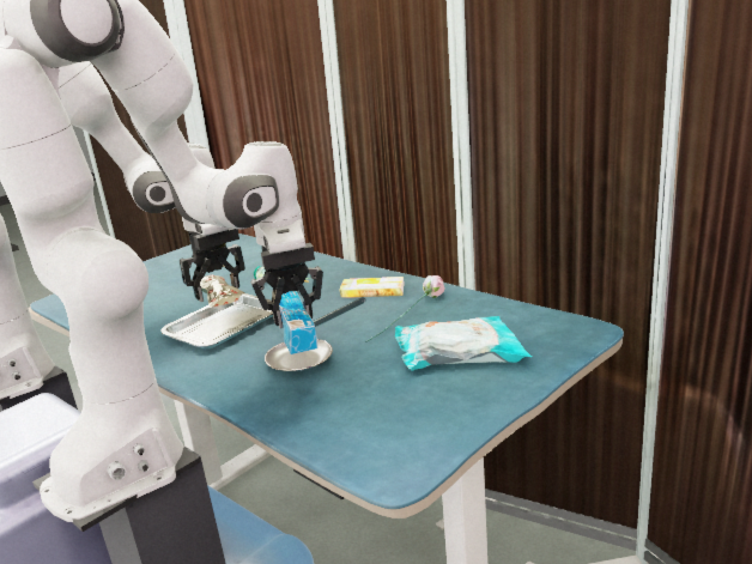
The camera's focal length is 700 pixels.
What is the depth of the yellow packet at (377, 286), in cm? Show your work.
True size ≈ 15.0 cm
Edges: (340, 288), (403, 286)
Size in pixels = √((403 − 340)² + (288 − 286)²) = 63 px
Distance = focal length × true size ÷ size in pixels = 700 × 15.0 ÷ 63 = 166.7 cm
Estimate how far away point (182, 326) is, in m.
1.601
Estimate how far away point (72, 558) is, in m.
1.210
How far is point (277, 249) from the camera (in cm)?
120.1
